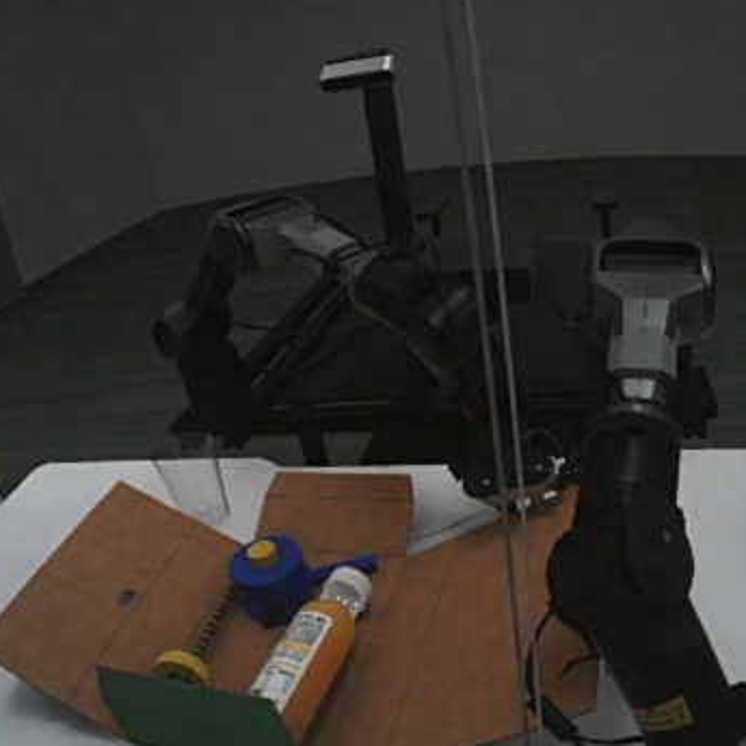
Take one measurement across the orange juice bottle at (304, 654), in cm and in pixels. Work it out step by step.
True span ~ 5.3 cm
Endpoints: (279, 641), (338, 672)
Span in pixels = sqrt((338 - 279)**2 + (672 - 641)**2) = 67 px
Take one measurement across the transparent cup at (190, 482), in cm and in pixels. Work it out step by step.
True span ~ 6.1 cm
Endpoints: (166, 488), (220, 476)
Span in pixels = sqrt((220 - 166)**2 + (488 - 476)**2) = 55 px
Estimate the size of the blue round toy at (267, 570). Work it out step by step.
True span ~ 7.0 cm
Endpoints: (231, 579), (304, 561)
Span in pixels = sqrt((304 - 231)**2 + (579 - 561)**2) = 75 px
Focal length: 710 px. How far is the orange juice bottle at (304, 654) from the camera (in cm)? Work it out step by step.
Depth = focal length * true span / span in pixels = 710 * 5.3 / 67 = 56.2 cm
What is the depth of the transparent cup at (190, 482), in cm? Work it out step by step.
Depth = focal length * true span / span in pixels = 710 * 6.1 / 55 = 78.7 cm
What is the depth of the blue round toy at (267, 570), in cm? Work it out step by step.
Depth = focal length * true span / span in pixels = 710 * 7.0 / 75 = 66.3 cm
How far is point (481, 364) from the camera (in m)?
0.572
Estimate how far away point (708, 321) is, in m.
0.492
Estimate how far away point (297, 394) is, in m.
1.064
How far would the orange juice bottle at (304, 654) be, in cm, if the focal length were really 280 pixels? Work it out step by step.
Depth = focal length * true span / span in pixels = 280 * 5.3 / 67 = 22.1 cm
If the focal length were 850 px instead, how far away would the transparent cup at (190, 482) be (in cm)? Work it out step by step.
Depth = focal length * true span / span in pixels = 850 * 6.1 / 55 = 94.3 cm
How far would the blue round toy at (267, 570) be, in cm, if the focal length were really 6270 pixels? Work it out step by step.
Depth = focal length * true span / span in pixels = 6270 * 7.0 / 75 = 585.2 cm
